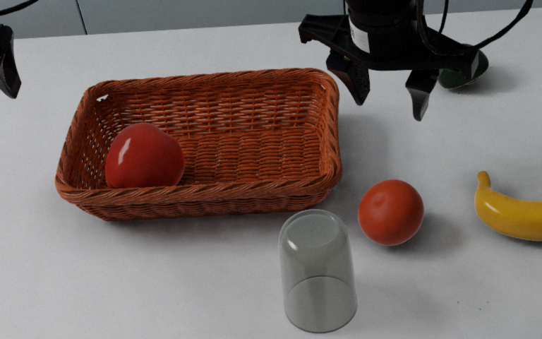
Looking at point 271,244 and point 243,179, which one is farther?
point 243,179

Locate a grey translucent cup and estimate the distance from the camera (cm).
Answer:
[322,254], 69.2 cm

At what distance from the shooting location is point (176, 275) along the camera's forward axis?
822 mm

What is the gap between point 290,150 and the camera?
93.5cm

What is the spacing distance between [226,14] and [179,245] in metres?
0.541

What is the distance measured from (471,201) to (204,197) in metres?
0.270

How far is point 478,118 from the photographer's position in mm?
950

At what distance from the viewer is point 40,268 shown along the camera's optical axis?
0.849 meters

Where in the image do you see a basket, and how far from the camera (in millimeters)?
(243, 202), 830 millimeters

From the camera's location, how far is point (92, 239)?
87.3cm

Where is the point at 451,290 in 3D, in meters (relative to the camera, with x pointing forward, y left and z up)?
(0.771, -0.165, -0.110)

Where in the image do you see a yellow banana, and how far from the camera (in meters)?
(529,222), 0.782 meters

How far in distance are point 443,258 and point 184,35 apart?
1.715 ft

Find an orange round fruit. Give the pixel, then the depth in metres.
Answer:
(386, 215), 0.786 metres

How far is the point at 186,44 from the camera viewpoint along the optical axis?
113.3 cm

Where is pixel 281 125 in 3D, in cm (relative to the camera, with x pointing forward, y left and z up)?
(95.8, -1.2, 5.0)

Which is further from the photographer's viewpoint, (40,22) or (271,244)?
(40,22)

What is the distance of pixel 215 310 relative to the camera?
0.784 m

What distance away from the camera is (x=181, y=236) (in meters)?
0.861

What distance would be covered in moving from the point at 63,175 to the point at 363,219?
300mm

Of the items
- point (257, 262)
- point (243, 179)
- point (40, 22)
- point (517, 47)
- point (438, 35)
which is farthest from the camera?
point (40, 22)
